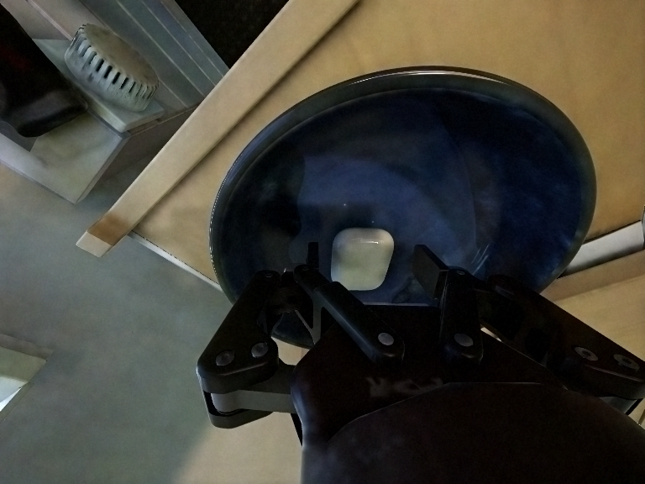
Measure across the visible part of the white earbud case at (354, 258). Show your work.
Real size ~ 4.2 cm
Opposite edges: (331, 258), (390, 258)
Size in the image = 390 - 331 = 59 px
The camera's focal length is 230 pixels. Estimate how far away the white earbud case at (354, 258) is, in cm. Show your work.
Distance from the camera = focal length * real size / size in the image = 230 * 4.2 / 59 = 16.4 cm
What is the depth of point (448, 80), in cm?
6.5
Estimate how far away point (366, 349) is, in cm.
7.1
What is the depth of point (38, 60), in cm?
17.1
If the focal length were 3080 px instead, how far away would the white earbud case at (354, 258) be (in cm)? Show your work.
Distance from the camera = focal length * real size / size in the image = 3080 * 4.2 / 59 = 219.3 cm
